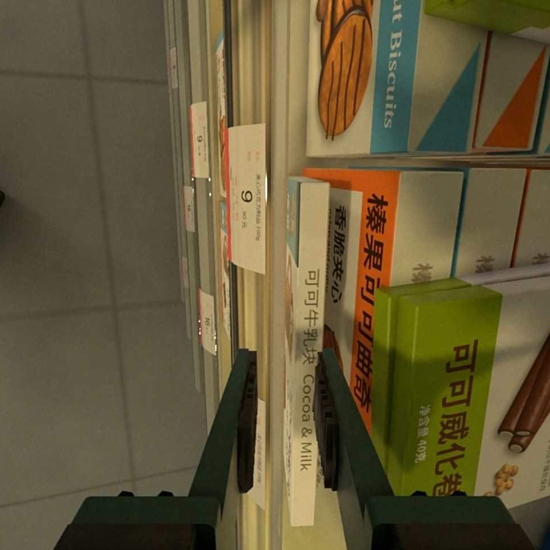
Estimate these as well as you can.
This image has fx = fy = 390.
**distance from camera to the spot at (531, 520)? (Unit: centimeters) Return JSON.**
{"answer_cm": 37.8}

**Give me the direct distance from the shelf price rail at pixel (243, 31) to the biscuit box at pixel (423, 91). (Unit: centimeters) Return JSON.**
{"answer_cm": 12.5}

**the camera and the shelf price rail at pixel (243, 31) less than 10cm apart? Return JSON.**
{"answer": false}

